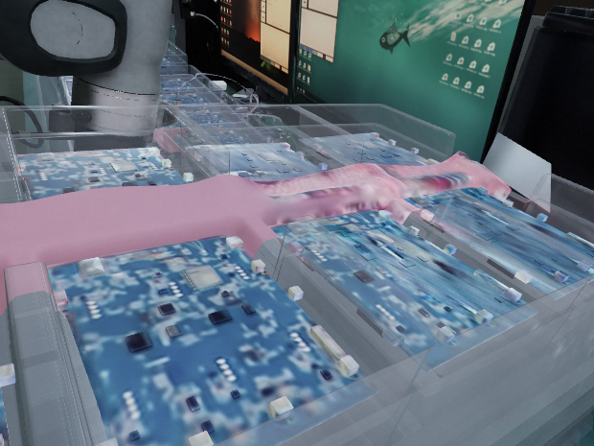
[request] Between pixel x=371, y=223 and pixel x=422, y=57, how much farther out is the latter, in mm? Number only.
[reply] 364
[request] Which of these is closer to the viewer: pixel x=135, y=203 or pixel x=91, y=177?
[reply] pixel x=135, y=203
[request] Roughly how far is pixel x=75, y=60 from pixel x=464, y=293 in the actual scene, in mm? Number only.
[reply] 363
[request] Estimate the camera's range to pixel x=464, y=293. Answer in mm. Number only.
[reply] 277
